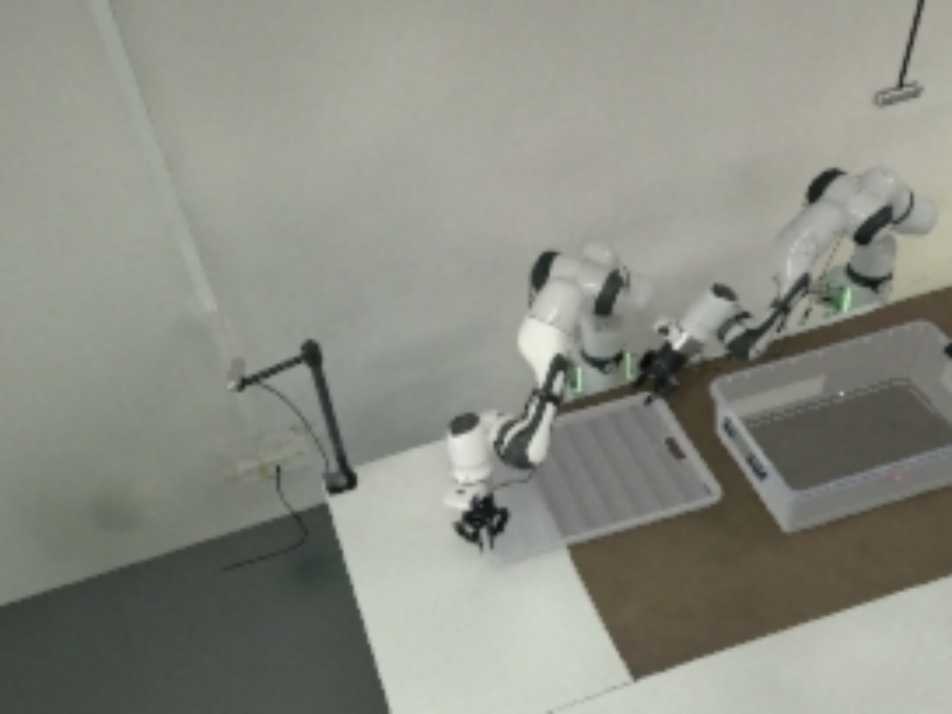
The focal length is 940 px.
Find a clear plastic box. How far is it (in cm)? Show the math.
Pixel: (810, 428)
Edge pixels: (848, 340), (894, 500)
Span in pixels = √((894 − 848)² + (500 − 340)²) = 166 px
True span ≈ 41.4 cm
Distance from the camera = focal length × true span ÷ span in pixels = 940 × 41.4 ÷ 166 = 234.4 cm
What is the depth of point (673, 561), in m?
2.12
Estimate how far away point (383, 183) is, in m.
2.55
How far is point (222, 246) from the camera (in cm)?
253.0
